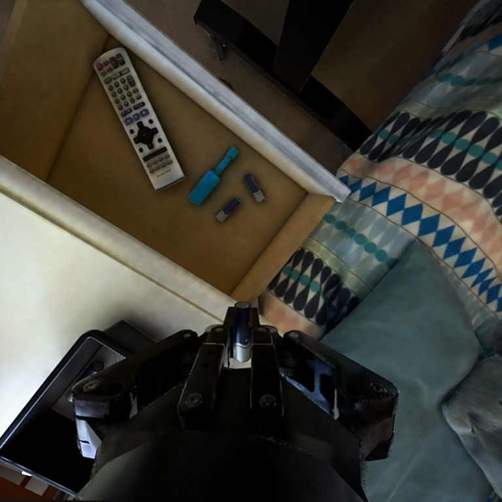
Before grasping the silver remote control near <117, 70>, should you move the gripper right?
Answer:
Nope
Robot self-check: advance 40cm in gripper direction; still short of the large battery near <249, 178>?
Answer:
Nope
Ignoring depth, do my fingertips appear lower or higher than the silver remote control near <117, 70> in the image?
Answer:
The fingertips are lower in the image.
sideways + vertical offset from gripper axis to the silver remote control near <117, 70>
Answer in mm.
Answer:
Shift 179mm left and 288mm up.
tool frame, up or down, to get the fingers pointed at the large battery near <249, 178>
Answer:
Move the gripper up.
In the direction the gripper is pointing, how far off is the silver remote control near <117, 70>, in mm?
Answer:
163mm in the pointing direction.
